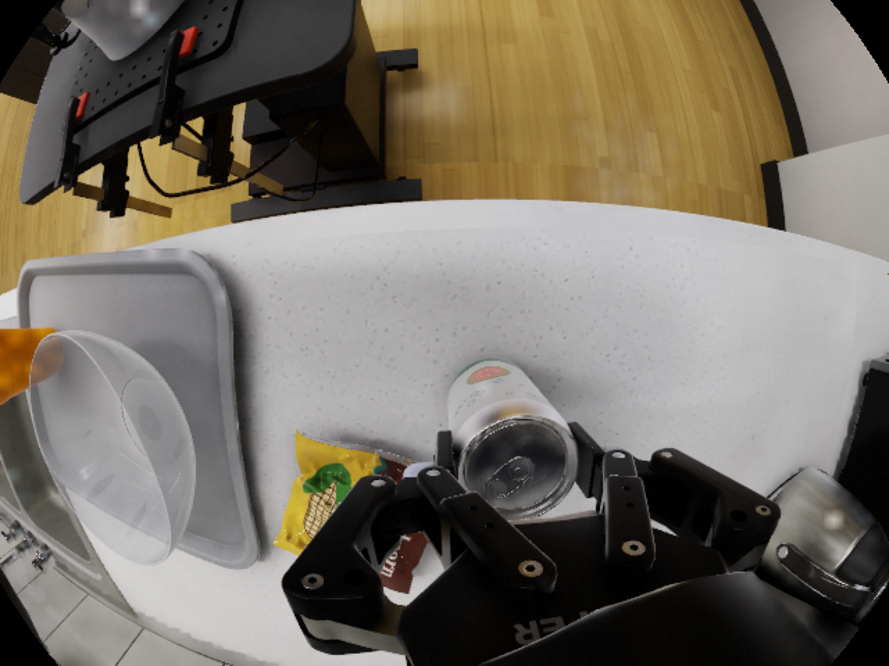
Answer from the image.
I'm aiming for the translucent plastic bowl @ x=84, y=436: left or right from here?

Left.

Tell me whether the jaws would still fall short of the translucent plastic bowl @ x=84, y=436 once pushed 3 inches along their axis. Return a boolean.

False

